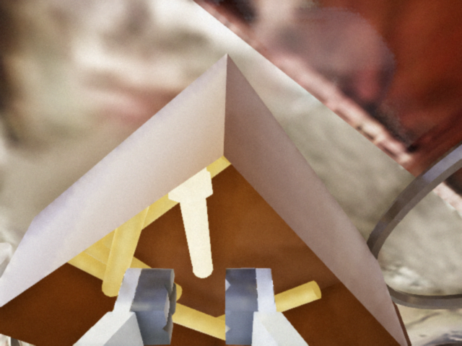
Q1. Looking at the image, how far left or right of the fingertips is the yellow cylindrical rod at <310, 287>?
[A] left: 4 cm [B] right: 4 cm
A1. [B] right: 4 cm

Q2. State the lateral offset of the dark cable at <410, 192> with respect to the gripper tips.
[A] left: 7 cm [B] right: 7 cm
A2. [B] right: 7 cm

Q3. Are the gripper fingertips closer than 2 cm to point <310, 171>?
[A] Yes [B] No
A3. [B] No

Q4. how far sideways is point <343, 201> from the tool tip
[A] left: 5 cm [B] right: 5 cm
A4. [B] right: 5 cm

Q5. Tool tip moves 1 cm along its heading. Still short of the dark cable at <410, 192> afterwards?
[A] No [B] Yes
A5. [B] Yes

Q6. How much more forward travel do the fingers need to be level with point <283, 272>?
[A] 2 cm [B] 1 cm
A6. [A] 2 cm

Q7. What lateral correction lines the TCP up with point <283, 272>?
[A] left: 3 cm [B] right: 3 cm
A7. [B] right: 3 cm

Q8. From the camera, how far is the yellow cylindrical rod at <310, 287>?
[A] 9 cm [B] 15 cm
A8. [B] 15 cm

